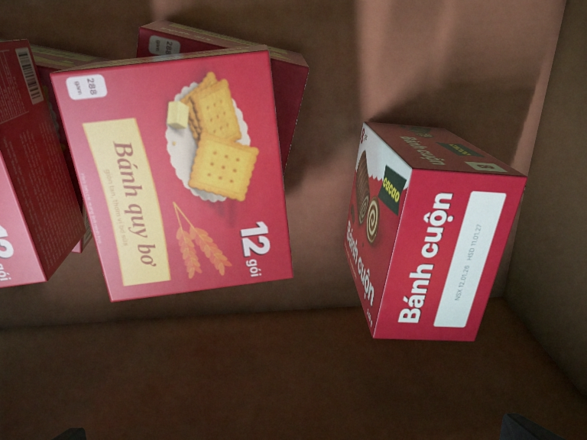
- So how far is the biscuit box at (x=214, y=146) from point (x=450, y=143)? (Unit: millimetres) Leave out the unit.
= 154
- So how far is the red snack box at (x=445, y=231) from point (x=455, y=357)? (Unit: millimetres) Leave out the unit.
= 137
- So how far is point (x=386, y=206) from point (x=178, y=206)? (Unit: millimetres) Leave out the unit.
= 108
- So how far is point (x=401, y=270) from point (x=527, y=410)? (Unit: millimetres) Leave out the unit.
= 130
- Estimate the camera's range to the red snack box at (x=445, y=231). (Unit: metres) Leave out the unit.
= 0.244
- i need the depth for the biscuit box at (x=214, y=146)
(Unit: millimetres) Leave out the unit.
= 216
